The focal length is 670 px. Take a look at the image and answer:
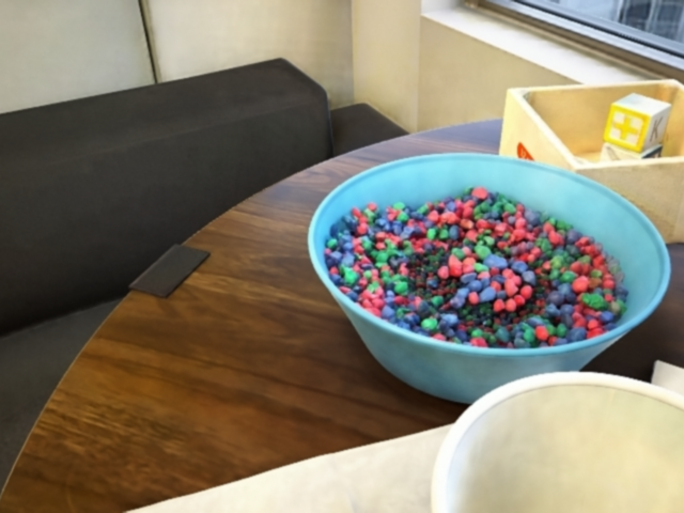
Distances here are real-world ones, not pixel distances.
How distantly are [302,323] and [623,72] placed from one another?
3.619 feet

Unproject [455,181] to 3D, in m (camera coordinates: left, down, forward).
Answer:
(-0.070, -0.046, 0.409)

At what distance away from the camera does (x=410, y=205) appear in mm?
406

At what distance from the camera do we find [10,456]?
1122 millimetres

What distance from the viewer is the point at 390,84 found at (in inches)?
72.41

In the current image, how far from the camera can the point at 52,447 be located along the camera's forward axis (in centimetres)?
31.4

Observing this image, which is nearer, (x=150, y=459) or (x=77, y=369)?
(x=150, y=459)

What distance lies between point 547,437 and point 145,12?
5.459 feet

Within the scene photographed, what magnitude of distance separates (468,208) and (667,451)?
0.732ft

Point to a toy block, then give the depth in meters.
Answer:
[647, 117], 0.451 meters

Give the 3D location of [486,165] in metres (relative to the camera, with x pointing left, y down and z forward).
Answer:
(-0.088, -0.055, 0.406)

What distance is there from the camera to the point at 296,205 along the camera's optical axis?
490 mm

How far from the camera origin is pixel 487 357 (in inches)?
10.62

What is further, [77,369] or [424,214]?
[424,214]

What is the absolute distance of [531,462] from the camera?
0.658 ft

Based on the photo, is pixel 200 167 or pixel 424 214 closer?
pixel 424 214

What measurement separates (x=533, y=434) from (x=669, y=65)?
1208mm

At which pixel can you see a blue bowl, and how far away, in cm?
[405, 357], 30.0 cm

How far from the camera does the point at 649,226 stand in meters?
0.339
